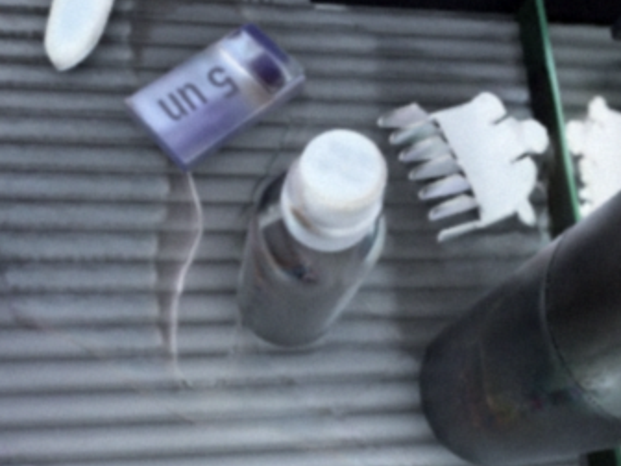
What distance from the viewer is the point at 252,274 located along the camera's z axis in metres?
0.215

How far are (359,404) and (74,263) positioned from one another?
0.342 ft

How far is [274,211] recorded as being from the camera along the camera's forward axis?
0.196 metres

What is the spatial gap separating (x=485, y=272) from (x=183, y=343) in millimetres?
109

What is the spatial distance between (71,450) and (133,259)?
6.4 centimetres

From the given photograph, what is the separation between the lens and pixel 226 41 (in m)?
0.281

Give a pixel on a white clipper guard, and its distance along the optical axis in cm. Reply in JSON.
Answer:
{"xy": [494, 156], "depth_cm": 28.6}

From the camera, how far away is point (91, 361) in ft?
0.800

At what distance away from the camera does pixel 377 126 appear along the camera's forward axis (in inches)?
11.56

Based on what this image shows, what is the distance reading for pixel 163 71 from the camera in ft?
0.941

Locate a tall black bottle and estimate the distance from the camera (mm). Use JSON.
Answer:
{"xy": [492, 357], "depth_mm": 195}

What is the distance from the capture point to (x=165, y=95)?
0.271 m

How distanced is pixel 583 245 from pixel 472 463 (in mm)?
115

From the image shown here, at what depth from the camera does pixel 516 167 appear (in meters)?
0.283

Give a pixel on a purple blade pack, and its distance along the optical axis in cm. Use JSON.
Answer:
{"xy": [202, 110], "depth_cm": 27.1}

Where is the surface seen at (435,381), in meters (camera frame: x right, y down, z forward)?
(0.039, 0.046, 0.238)

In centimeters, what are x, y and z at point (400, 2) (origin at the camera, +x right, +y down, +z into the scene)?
(3.5, -9.0, 31.2)
